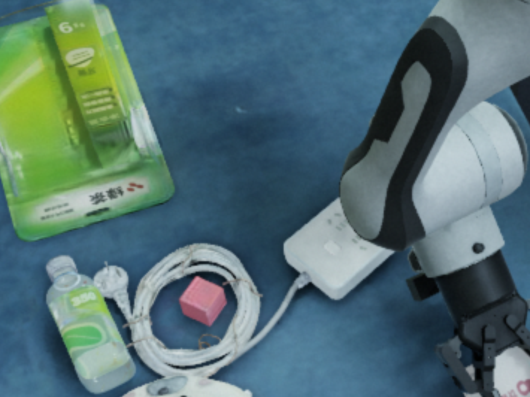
Q: With the gripper opened to 9.1 centimetres, will the red cube at <199, 294> fit between the fingers?
A: Yes.
Q: Need depth of the red cube at <199, 294> from the camera.
A: 114.4 centimetres.
Q: Quick check: width of the clear bottle at <100, 358>?
A: 5.6 centimetres.
